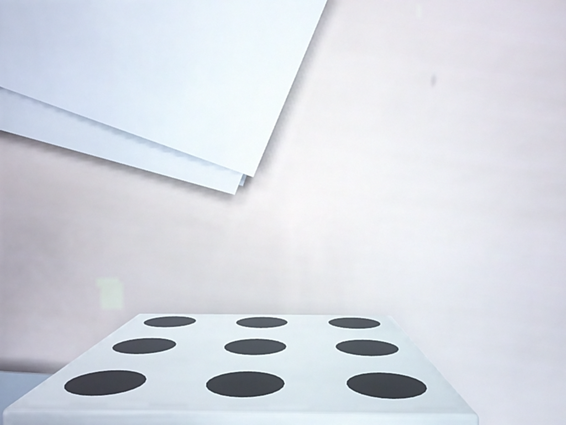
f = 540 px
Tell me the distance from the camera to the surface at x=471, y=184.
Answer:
about 16.8 cm
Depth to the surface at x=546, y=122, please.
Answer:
about 16.7 cm
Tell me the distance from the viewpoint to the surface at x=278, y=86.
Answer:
about 16.3 cm
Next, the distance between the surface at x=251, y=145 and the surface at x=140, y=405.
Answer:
about 10.7 cm
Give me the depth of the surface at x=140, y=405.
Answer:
about 6.5 cm
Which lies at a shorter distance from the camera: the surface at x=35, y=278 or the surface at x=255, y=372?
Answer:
the surface at x=255, y=372
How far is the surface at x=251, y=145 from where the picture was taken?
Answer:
about 16.2 cm
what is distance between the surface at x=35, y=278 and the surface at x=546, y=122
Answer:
about 16.7 cm
